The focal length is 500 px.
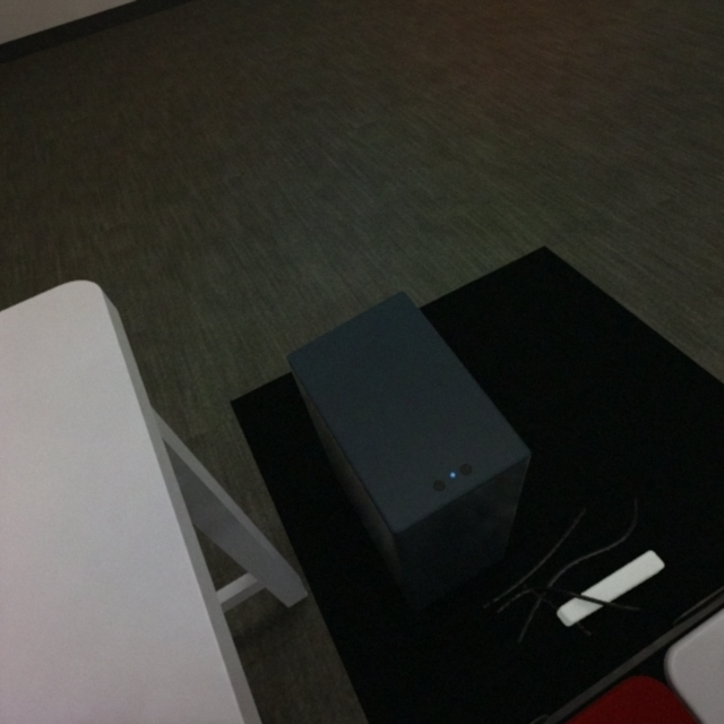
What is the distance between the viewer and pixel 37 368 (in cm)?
33.1

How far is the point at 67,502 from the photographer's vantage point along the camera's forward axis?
0.873 feet

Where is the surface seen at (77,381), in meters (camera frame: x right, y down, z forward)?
(-0.180, 0.013, 0.318)

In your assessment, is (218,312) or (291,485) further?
(218,312)

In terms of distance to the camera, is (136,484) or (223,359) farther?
(223,359)

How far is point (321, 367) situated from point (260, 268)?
2.879ft

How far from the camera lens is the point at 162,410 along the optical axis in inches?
48.69

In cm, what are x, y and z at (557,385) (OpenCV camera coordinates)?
(43.6, 5.2, 112.2)

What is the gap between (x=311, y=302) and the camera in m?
1.393

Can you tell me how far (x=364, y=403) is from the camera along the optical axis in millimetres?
673

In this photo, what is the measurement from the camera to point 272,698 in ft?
2.738

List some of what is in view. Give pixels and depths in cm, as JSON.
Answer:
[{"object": "power strip", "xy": [635, 569], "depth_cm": 84.4}, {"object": "computer tower", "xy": [412, 391], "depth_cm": 67.3}]

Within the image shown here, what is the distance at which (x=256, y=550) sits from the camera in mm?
702

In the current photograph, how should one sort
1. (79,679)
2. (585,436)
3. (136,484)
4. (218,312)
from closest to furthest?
1. (79,679)
2. (136,484)
3. (585,436)
4. (218,312)

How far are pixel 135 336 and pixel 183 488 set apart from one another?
1.012m

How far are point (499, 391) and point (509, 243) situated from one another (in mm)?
510

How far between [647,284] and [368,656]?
3.524 feet

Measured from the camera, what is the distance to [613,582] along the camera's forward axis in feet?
2.746
